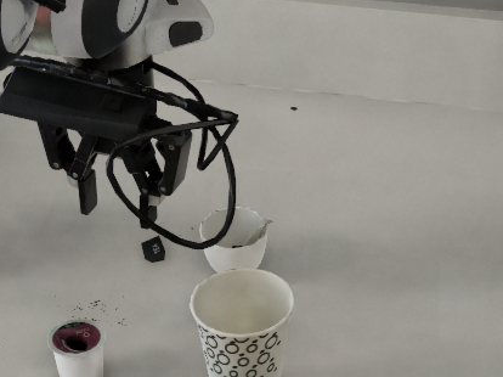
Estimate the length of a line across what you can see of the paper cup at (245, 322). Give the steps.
Real size ≈ 7.8 cm
Opposite edges: (196, 322), (288, 322)
Size in the image = 288 - 196 = 92 px
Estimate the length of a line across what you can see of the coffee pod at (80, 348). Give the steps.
Real size ≈ 4.5 cm
Opposite edges: (50, 348), (101, 348)
Size in the image = 101 - 50 = 51 px
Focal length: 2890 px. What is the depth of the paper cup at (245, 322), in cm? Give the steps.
Depth = focal length × real size / size in the image = 2890 × 7.8 / 92 = 245.0 cm
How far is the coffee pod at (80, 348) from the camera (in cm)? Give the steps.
Depth = focal length × real size / size in the image = 2890 × 4.5 / 51 = 255.0 cm
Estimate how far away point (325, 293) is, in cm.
262.0
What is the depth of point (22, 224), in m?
2.73
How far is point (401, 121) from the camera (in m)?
2.82
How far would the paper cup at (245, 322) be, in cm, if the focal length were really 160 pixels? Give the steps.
Depth = focal length × real size / size in the image = 160 × 7.8 / 92 = 13.6 cm
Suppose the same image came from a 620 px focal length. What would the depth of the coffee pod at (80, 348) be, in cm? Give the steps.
Depth = focal length × real size / size in the image = 620 × 4.5 / 51 = 54.7 cm
